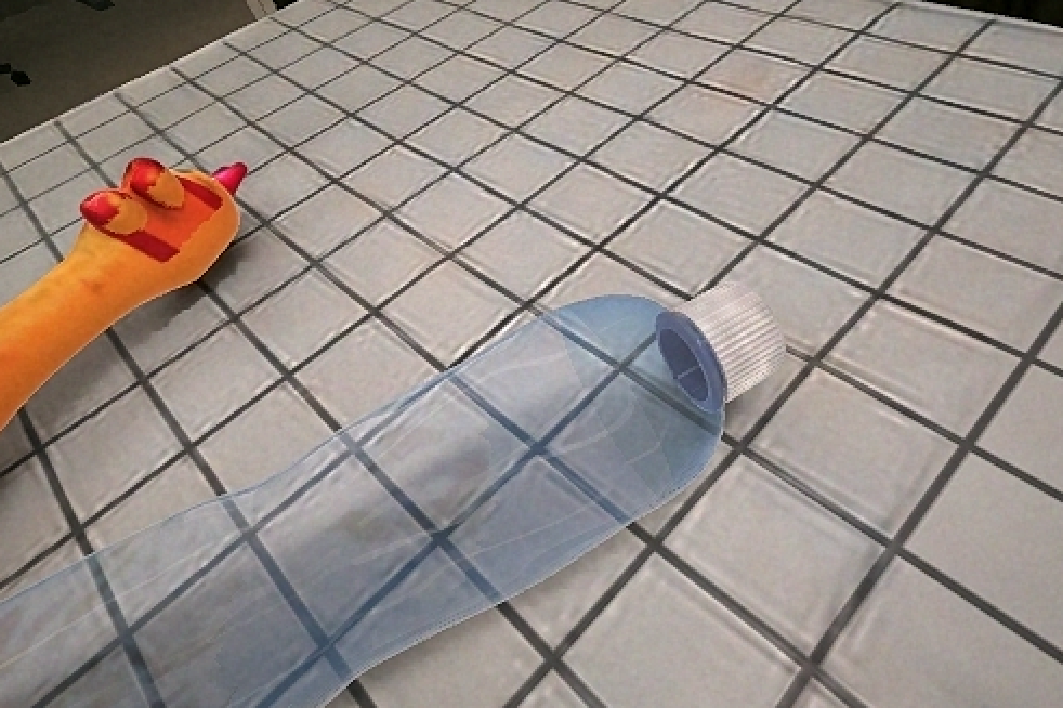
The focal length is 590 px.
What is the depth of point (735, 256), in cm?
21.7
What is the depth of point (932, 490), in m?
0.156
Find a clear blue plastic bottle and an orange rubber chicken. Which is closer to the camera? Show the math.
Clear blue plastic bottle: pixel (479, 518), depth: about 11.6 cm
Orange rubber chicken: pixel (98, 278), depth: about 21.1 cm
Comparison: 11.6 < 21.1
Closer: clear blue plastic bottle
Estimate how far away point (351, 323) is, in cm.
22.5
